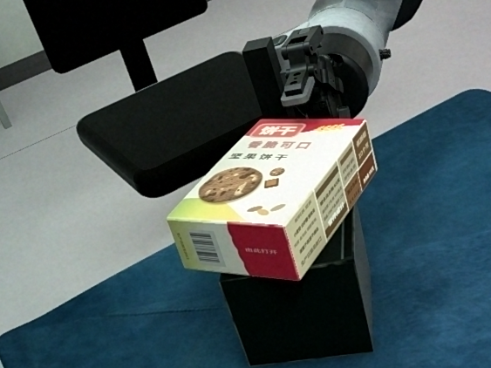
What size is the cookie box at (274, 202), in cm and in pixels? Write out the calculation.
Real size ~ 16.6 cm
Edge pixels: (211, 271), (353, 118)
Size in the image = sqrt((353 - 211)**2 + (271 - 118)**2) = 209 px
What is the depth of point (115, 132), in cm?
176.3
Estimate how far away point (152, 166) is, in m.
1.587
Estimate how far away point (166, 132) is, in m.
1.696
